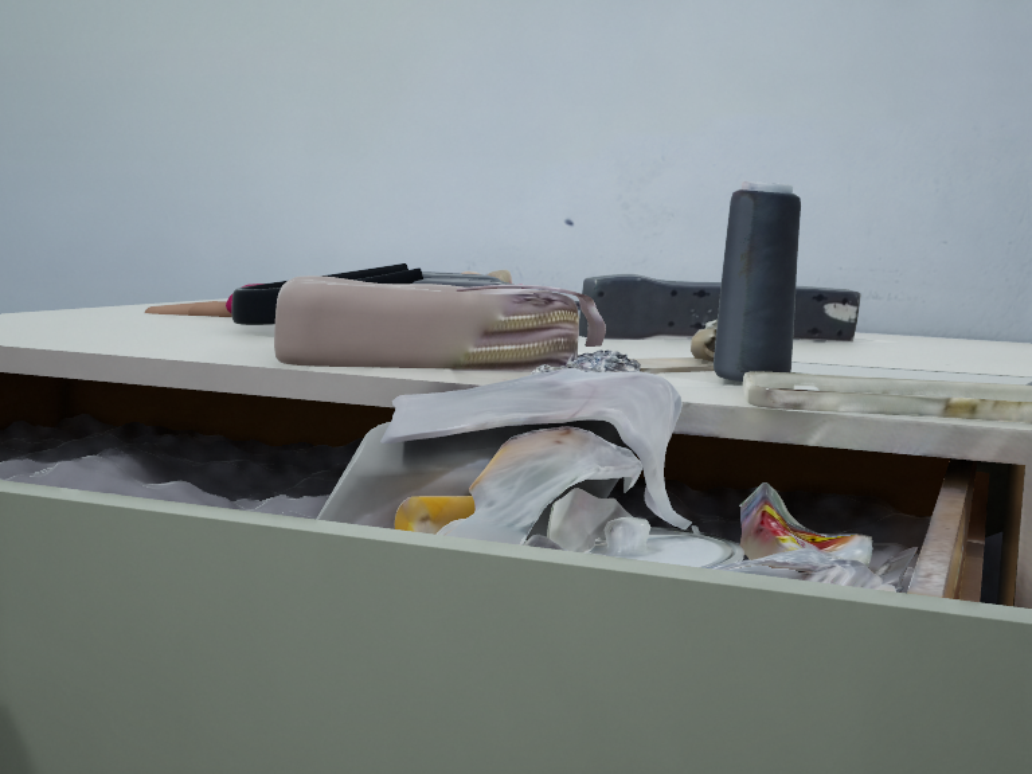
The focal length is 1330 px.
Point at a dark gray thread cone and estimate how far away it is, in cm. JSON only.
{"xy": [747, 296], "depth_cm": 74.2}
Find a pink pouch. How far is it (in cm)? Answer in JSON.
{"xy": [410, 328], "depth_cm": 77.2}
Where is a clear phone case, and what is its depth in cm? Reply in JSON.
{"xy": [884, 390], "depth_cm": 71.8}
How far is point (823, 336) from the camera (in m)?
1.093
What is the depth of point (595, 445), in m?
0.594
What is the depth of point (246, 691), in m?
0.456
